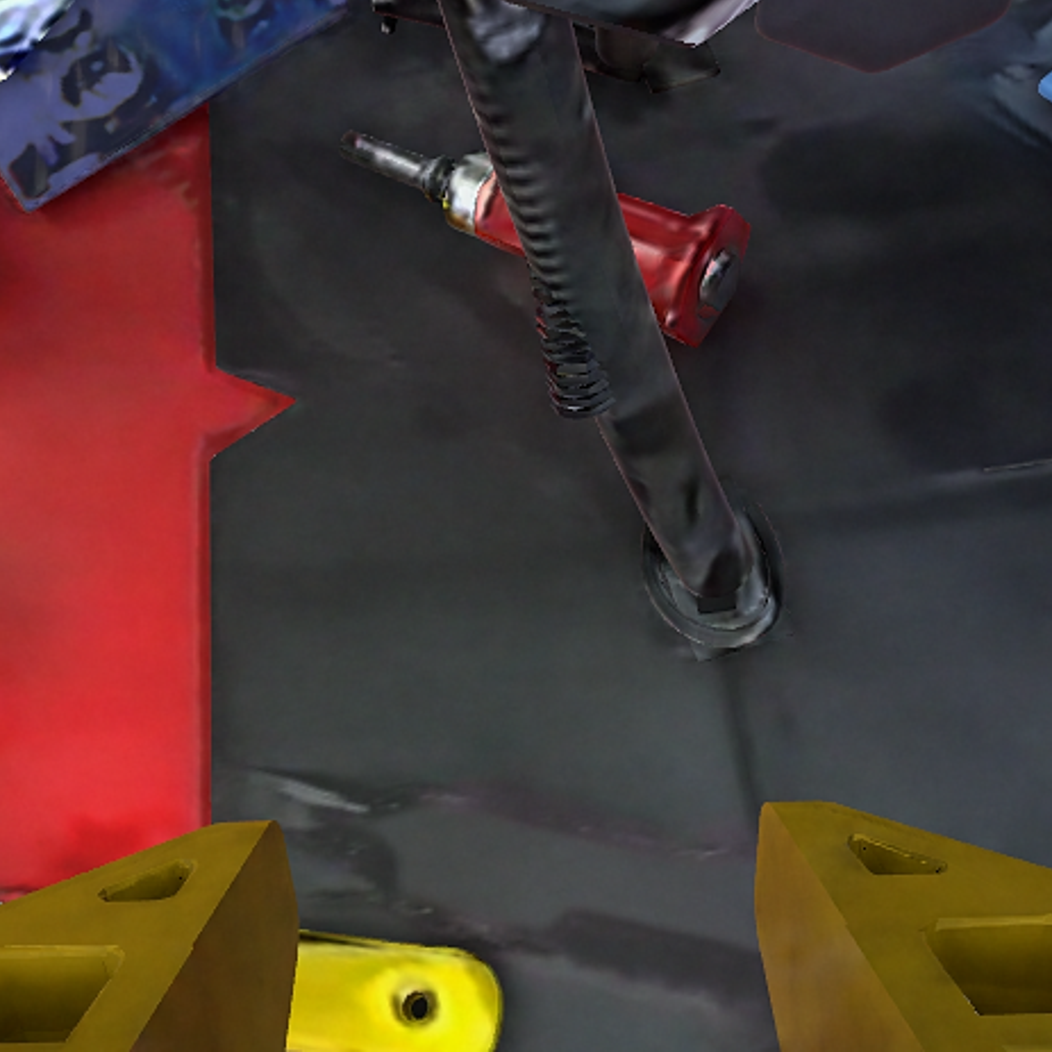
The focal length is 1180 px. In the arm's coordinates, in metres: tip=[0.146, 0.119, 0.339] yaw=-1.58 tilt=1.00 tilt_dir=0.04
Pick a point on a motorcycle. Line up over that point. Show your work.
Motorcycle: at (528, 139)
Where the gripper would land: (615, 1032)
Gap right in the image ≈ -0.001 m
Gap up in the image ≈ 0.164 m
Image right, in the arm's axes = (cos(yaw), sin(yaw)) = (cos(-1.58), sin(-1.58)) = (-0.009, -1.000)
Image up, in the arm's axes = (-sin(yaw), cos(yaw)) = (1.000, -0.009)
Move = gap right × image right + gap up × image up = -0.001 × (-0.009, -1.000) + 0.164 × (1.000, -0.009) = (0.164, 0.000) m
New position = tip + move = (0.146, 0.119) + (0.164, 0.000) = (0.310, 0.119) m
Distance to move = √(0.164² + 0.000²) = 0.164 m
Lined up already (within 0.02 m)? 0.164 ≥ 0.02, so no
